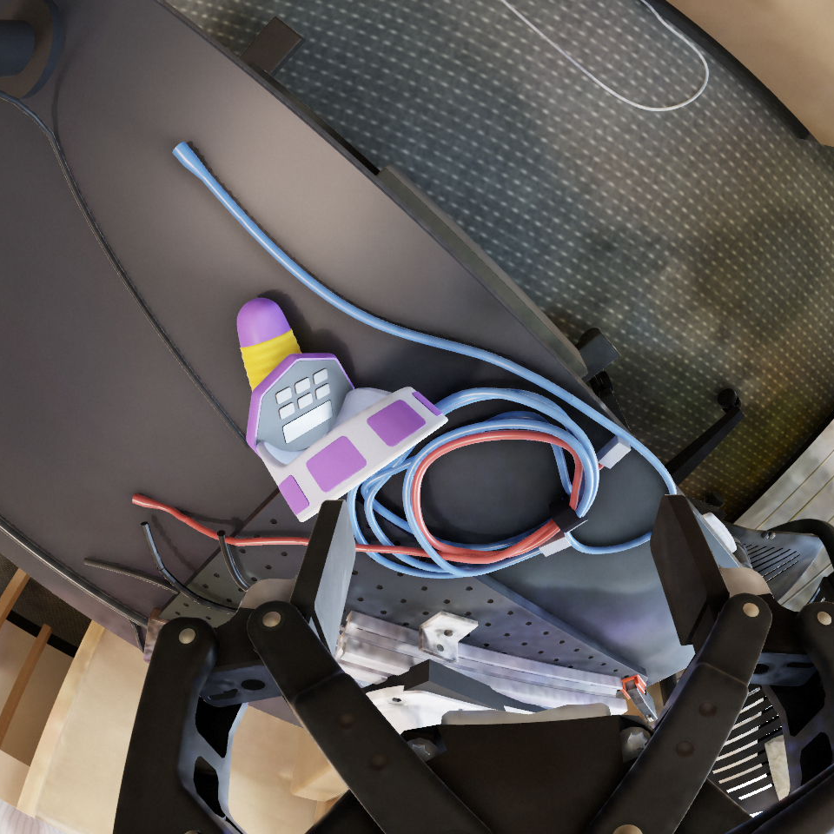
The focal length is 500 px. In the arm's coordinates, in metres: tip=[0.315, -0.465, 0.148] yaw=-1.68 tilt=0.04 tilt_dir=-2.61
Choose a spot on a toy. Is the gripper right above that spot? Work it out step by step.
Toy: at (318, 433)
Going straight down, the gripper lands at: (481, 308)
Offset right in the picture ≈ -0.094 m
Offset up in the picture ≈ -0.062 m
Picture right, in the arm's axes = (cos(yaw), sin(yaw)) = (cos(-1.68), sin(-1.68)) = (-0.109, -0.994)
Picture up, in the arm's axes = (-sin(yaw), cos(yaw)) = (0.994, -0.109)
Move = offset right × picture right + offset up × picture up = -0.094 × (-0.109, -0.994) + (-0.062) × (0.994, -0.109) = (-0.051, 0.100) m
New position = tip + move = (0.315, -0.465) + (-0.051, 0.100) = (0.264, -0.365) m
Length of the move = √((-0.051)² + 0.100²) = 0.112 m
Lined up (within 0.02 m)? 0.112 ≥ 0.02, so no
